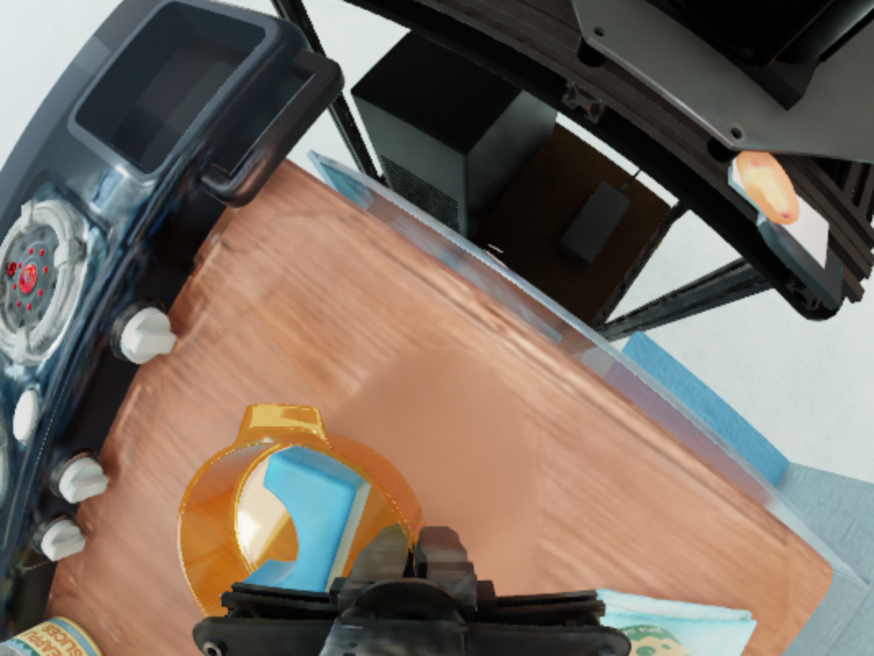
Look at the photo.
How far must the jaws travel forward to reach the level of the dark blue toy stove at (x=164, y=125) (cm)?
roughly 5cm
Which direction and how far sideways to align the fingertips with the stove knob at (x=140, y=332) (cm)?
13cm left
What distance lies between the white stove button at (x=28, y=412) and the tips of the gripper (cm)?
roughly 21cm
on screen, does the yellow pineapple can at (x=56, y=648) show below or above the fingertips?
below
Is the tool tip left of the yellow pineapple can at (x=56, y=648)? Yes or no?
no
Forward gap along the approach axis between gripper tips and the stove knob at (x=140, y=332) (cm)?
roughly 3cm
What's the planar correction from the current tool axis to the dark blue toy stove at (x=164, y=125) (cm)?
15cm left, then 20cm up
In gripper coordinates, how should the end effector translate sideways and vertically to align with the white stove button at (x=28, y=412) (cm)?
20cm left, then 4cm up
